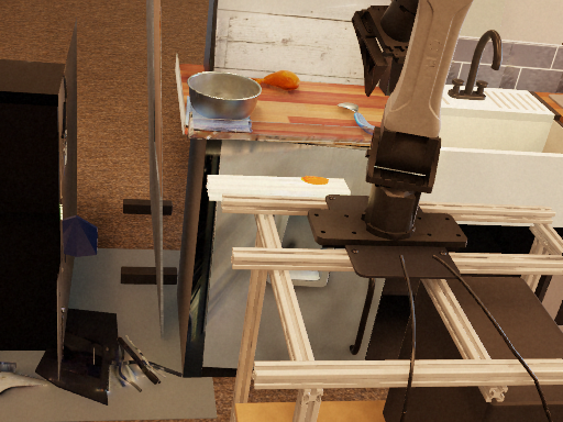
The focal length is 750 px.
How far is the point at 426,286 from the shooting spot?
939 mm

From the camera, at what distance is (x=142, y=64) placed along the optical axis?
280.9cm

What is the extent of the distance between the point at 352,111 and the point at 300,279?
0.306 metres

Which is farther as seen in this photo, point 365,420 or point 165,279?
point 165,279

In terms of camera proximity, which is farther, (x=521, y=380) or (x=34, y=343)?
(x=34, y=343)

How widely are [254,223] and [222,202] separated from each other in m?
0.265

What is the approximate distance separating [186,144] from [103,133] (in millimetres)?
251

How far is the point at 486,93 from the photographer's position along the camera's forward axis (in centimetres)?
146.2

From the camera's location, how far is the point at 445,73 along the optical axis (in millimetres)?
826

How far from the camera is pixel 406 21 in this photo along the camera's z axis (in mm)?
1072

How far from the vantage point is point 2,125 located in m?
1.166

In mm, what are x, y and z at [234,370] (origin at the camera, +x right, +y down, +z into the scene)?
(-89, 306, 1427)

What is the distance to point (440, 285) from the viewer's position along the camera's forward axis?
92.8cm

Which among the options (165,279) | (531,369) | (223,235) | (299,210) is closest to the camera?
(531,369)

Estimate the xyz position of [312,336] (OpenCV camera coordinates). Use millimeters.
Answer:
(58, 234, 1388)

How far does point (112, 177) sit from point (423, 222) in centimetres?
125.0

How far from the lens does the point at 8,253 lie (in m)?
1.302
